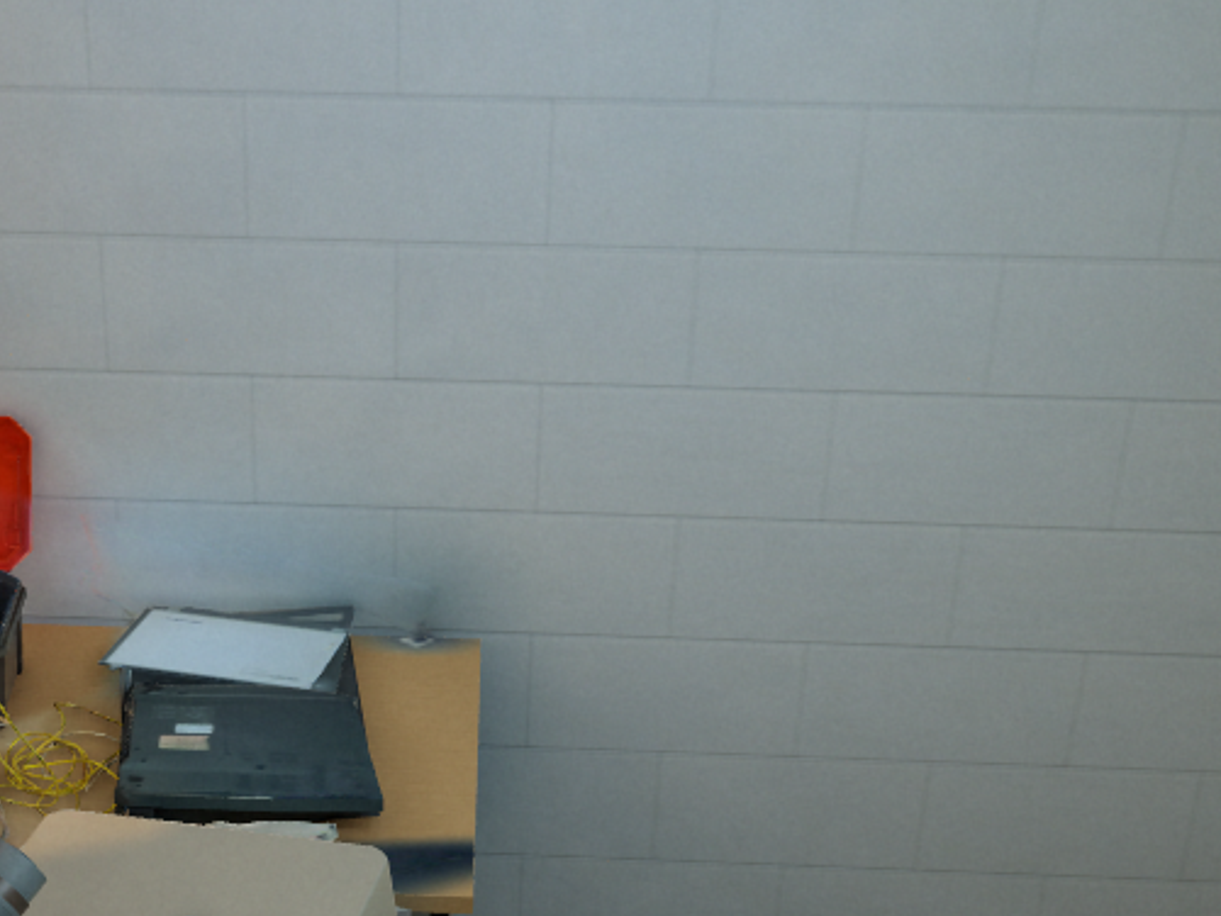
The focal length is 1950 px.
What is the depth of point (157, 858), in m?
2.145
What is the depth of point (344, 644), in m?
2.720
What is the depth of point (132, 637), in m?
2.735
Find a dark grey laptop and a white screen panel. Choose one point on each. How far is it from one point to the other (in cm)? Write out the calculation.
Dark grey laptop: at (222, 722), depth ~ 247.7 cm
White screen panel: at (235, 658), depth ~ 267.4 cm
Gap in the image plane ~ 5.7 cm
Depth gap = 267.4 - 247.7 = 19.7 cm
Total distance = sqrt(gap in the image plane**2 + depth gap**2) = sqrt(5.7**2 + 19.7**2) = 20.5 cm
